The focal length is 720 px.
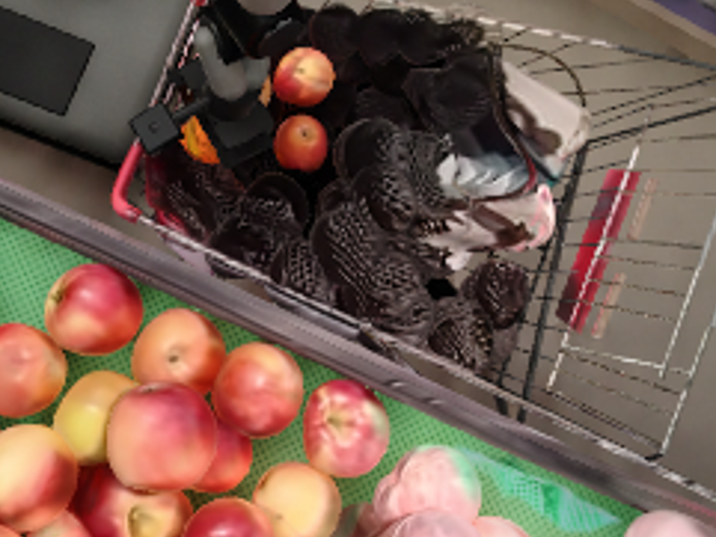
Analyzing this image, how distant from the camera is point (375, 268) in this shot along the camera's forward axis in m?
0.803

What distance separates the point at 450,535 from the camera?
559 millimetres

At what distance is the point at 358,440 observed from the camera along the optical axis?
578 mm

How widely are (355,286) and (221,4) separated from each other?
0.342 meters

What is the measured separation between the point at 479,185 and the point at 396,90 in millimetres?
209

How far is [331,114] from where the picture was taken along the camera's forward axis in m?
0.995

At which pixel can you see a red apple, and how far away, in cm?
[268,399], 57.5 cm

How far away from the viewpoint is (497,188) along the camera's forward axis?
0.863 metres

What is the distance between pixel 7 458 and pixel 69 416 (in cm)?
5.3

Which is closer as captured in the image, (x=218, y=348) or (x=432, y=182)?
(x=218, y=348)

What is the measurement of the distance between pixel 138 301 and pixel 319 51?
1.573 ft

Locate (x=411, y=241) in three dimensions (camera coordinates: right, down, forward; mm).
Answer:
(61, -32, 852)

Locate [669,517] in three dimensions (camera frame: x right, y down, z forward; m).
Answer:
(0.247, 0.198, 0.601)

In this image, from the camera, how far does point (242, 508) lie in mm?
542

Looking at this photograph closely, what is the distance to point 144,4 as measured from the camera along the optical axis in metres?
1.316

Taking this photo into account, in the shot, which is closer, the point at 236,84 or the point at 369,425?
the point at 369,425

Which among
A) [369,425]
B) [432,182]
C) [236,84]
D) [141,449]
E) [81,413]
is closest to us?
[141,449]

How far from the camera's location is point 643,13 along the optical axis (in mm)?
1656
